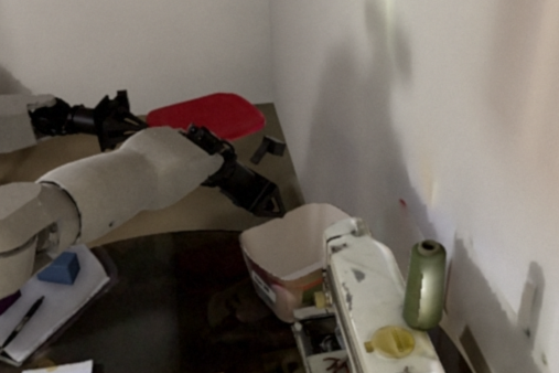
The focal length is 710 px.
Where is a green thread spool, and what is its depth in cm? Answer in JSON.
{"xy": [429, 290], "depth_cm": 84.5}
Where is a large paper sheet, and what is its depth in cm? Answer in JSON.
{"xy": [53, 309], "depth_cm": 129.8}
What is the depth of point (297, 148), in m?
2.988
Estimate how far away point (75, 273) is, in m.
1.354
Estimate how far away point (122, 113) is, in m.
1.468
